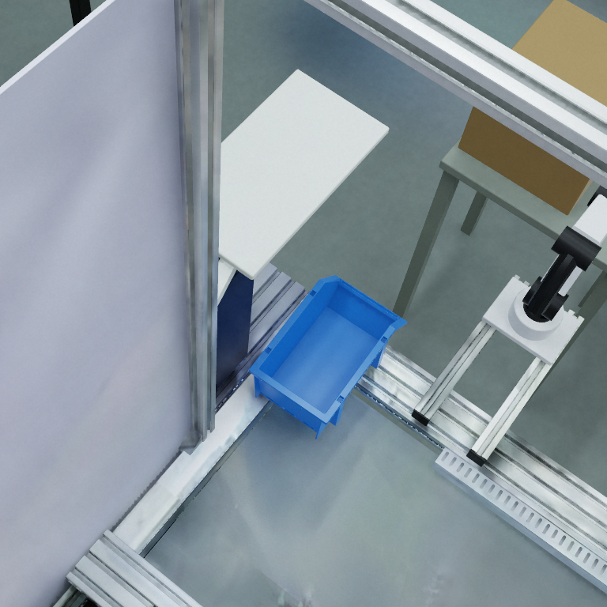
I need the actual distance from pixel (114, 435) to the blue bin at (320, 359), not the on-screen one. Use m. Roughly 0.47 meters.
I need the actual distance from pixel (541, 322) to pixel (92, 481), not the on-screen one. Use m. Roughly 0.76 meters.
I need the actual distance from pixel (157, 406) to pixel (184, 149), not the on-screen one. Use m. Roughly 0.51 meters.
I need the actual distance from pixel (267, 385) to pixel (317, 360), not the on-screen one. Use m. Roughly 0.12 meters.
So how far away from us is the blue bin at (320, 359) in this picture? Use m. Roughly 1.61 meters.
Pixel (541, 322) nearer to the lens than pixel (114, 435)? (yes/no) No.
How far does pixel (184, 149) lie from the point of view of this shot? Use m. Roughly 0.89 meters.
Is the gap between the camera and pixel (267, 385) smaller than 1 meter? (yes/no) No.
